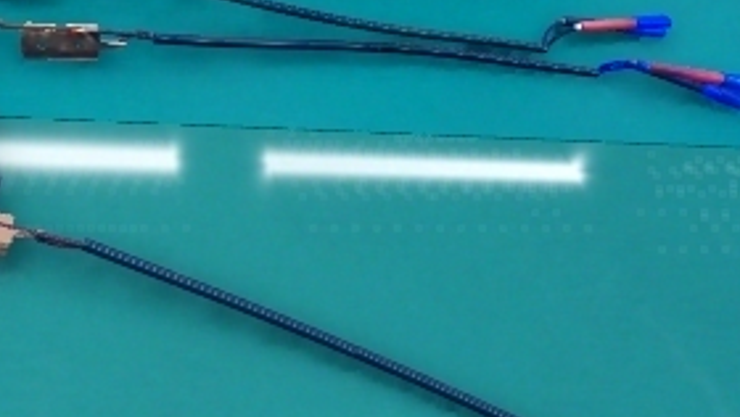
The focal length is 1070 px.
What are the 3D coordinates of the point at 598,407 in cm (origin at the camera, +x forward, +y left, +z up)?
(46.6, -9.3, -8.3)

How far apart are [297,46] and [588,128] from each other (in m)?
0.16

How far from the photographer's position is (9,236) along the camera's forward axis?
1.308 feet

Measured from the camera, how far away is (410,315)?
18.28 inches

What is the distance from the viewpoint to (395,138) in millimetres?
541

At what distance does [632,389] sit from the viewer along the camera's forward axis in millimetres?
480

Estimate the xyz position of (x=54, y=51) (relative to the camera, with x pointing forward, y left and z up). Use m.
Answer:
(0.489, 0.149, 0.075)

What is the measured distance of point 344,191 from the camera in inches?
19.80

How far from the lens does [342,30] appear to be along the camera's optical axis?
0.59 meters

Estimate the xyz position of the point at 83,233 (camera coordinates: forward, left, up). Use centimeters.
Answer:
(43.2, 11.9, -1.0)

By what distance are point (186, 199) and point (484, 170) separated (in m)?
0.16

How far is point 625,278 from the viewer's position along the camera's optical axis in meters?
0.53

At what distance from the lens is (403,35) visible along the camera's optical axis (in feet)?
1.93

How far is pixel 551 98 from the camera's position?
607mm
